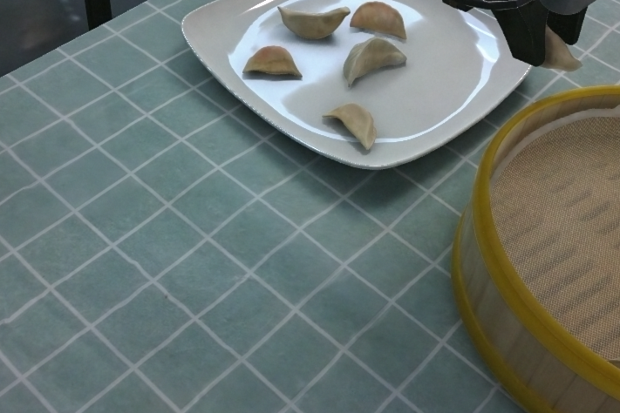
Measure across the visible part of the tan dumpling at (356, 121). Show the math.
Physical span ≈ 3.7 cm
Edges: (337, 107), (376, 136)
Apparent span = √((376 - 337)² + (136 - 107)²) = 49 px
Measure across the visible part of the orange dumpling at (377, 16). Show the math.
Physical span ≈ 4.3 cm
Edges: (355, 11), (403, 23)
Apparent span = √((403 - 355)² + (23 - 11)²) = 49 px
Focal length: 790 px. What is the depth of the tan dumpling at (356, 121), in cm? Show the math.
Depth = focal length × physical span / apparent span = 790 × 3.7 / 49 = 59.7 cm
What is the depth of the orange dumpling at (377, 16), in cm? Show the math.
Depth = focal length × physical span / apparent span = 790 × 4.3 / 49 = 69.3 cm
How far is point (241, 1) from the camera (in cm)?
68.4
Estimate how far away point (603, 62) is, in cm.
69.3
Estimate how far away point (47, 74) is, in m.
0.62
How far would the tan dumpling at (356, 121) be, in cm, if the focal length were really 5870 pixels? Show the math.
Depth = focal length × physical span / apparent span = 5870 × 3.7 / 49 = 443.2 cm
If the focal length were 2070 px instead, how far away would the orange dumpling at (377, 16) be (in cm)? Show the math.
Depth = focal length × physical span / apparent span = 2070 × 4.3 / 49 = 181.7 cm
